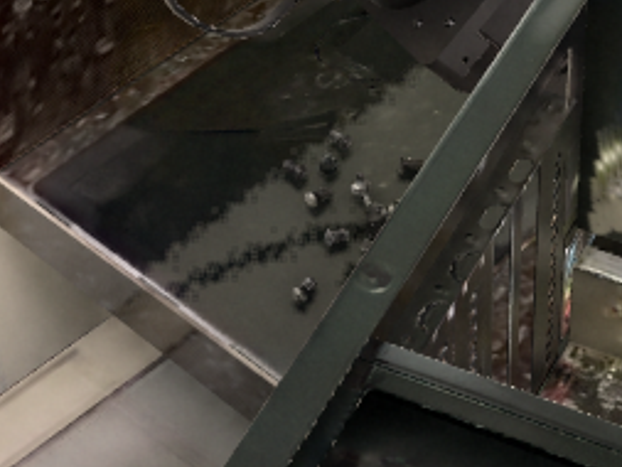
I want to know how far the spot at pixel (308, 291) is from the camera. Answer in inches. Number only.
28.3
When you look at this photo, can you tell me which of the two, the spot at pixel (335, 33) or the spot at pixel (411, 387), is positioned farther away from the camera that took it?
spot at pixel (335, 33)
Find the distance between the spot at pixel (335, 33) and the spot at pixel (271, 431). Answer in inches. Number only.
16.3
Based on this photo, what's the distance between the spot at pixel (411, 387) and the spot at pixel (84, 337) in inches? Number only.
15.3
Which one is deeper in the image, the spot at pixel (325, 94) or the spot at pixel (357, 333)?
spot at pixel (325, 94)
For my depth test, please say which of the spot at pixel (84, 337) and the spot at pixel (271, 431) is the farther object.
spot at pixel (84, 337)
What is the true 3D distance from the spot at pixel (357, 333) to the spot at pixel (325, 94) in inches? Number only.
14.1
